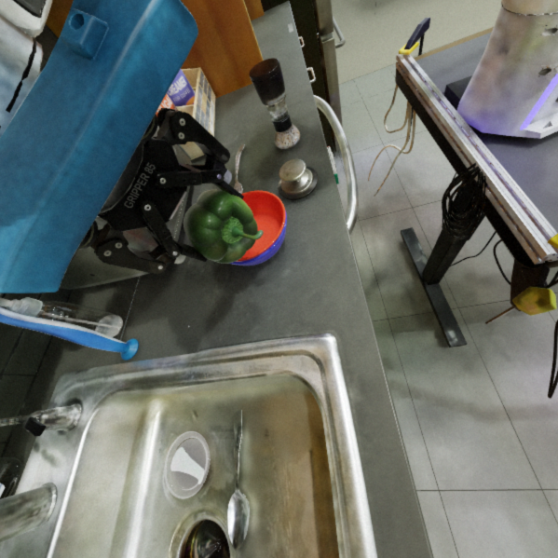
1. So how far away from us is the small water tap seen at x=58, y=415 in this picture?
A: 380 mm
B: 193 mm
A
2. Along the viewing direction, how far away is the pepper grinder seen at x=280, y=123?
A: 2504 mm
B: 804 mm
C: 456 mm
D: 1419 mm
C
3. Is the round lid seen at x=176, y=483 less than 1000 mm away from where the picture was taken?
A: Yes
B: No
A
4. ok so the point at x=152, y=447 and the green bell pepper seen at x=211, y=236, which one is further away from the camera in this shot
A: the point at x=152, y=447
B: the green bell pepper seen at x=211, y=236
A
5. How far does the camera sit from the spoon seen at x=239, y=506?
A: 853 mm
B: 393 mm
B
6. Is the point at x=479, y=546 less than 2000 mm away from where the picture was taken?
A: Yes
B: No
A
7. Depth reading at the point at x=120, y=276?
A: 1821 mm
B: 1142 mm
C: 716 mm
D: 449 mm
D
